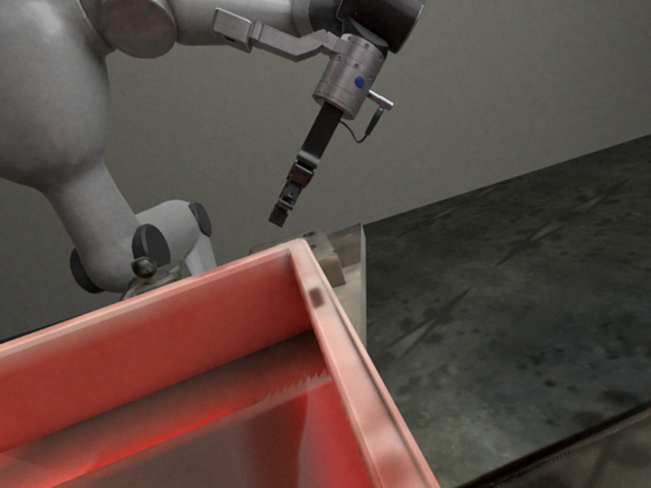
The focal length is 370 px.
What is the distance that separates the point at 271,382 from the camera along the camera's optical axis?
0.247 metres

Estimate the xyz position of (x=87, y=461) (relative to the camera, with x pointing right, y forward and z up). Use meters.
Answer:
(-0.148, 0.229, -0.135)

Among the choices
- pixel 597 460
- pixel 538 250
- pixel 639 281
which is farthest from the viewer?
pixel 538 250

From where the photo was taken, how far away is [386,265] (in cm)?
208.0

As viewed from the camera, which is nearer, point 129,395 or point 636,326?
point 129,395

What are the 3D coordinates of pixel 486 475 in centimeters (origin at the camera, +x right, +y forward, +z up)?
(41.6, 95.4, -60.0)

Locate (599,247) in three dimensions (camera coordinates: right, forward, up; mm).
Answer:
(1246, 1678, -16)

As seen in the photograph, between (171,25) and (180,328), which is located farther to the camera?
(171,25)

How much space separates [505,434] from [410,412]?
10.89 inches

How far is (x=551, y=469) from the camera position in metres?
0.924

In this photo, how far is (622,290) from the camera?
55.07 inches

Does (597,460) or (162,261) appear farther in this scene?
(597,460)

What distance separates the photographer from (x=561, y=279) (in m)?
1.557

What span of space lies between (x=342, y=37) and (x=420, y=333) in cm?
129.7

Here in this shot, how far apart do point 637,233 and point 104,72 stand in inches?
83.10

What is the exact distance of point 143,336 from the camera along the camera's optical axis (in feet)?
0.841

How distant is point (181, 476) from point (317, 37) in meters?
0.413

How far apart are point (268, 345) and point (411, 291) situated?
5.164ft

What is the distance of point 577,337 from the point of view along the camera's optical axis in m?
1.265

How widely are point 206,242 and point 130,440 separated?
849 mm

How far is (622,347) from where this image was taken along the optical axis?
1180mm

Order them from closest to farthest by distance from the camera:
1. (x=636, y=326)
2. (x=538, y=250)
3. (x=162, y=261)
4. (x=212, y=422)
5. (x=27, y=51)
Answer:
(x=212, y=422), (x=27, y=51), (x=162, y=261), (x=636, y=326), (x=538, y=250)

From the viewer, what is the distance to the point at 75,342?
246 millimetres
